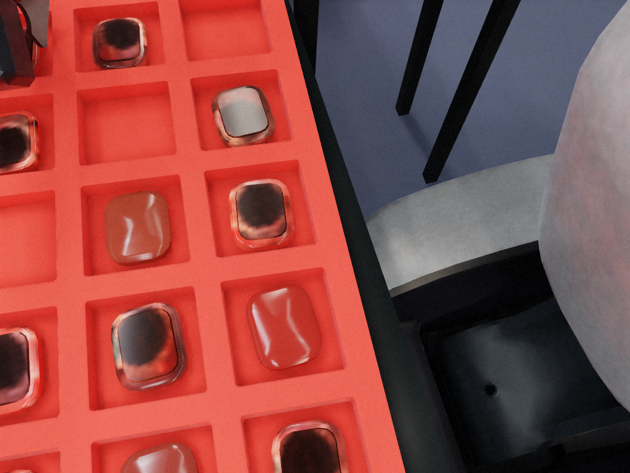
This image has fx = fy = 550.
How far is the orange-brown rounded square near [125, 222] from me, looking through this camera?
Answer:
28.4cm
How much distance separates the camera from pixel [37, 413]?
Answer:
25.2cm
What distance is there between pixel [317, 239] and the orange-brown rounded square near [125, 222]?
Answer:
10.0cm
Range to pixel [536, 324]?
Answer:
73.3cm
Need depth of pixel [46, 351] from the camera.
Answer:
26.4cm
